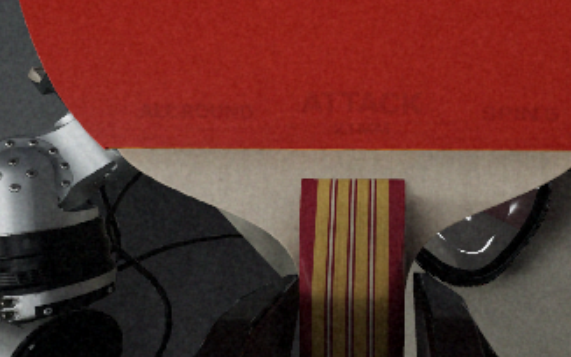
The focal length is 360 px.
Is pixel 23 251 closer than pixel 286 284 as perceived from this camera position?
No

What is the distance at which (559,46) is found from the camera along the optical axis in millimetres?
61

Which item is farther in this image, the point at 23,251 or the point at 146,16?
the point at 23,251

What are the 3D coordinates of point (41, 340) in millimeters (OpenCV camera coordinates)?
(-140, 99, 287)

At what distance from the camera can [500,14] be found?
64 mm

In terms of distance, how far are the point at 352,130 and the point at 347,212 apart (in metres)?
0.018

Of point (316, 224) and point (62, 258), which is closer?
point (316, 224)

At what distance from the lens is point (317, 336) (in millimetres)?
77

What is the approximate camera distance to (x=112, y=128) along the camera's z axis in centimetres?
8.9

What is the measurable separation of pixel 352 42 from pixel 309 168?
2.9 cm

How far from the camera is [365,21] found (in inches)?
2.84

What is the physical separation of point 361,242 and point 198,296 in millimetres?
1985

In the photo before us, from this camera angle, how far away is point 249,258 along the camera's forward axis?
1764 millimetres

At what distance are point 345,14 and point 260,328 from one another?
0.207ft

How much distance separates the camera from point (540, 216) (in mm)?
181

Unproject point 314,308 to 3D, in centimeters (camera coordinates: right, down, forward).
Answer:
(0.7, 2.6, 7.7)

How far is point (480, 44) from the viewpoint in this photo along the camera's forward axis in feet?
0.215

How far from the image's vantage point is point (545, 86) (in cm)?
6.3

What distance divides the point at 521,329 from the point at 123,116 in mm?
225

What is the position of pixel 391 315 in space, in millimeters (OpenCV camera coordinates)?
(23, 28, 73)

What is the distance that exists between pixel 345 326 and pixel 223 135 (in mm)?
47
